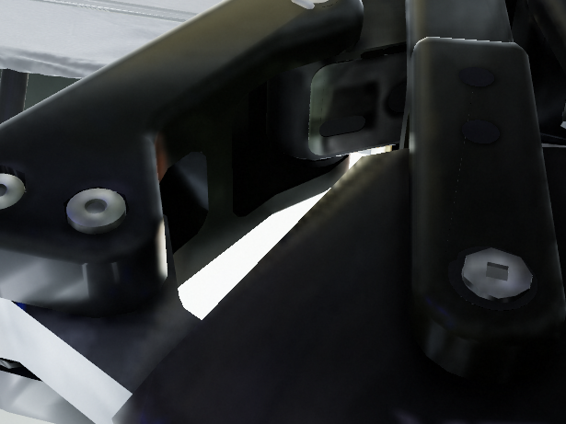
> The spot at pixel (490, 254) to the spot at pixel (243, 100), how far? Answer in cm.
around 5.3 cm
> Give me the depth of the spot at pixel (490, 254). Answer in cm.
around 8.1 cm
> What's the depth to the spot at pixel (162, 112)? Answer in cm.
around 10.1 cm
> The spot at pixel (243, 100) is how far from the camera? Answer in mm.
around 125 mm
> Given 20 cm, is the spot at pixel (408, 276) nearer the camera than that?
yes
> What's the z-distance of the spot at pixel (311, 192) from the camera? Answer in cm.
around 13.0 cm
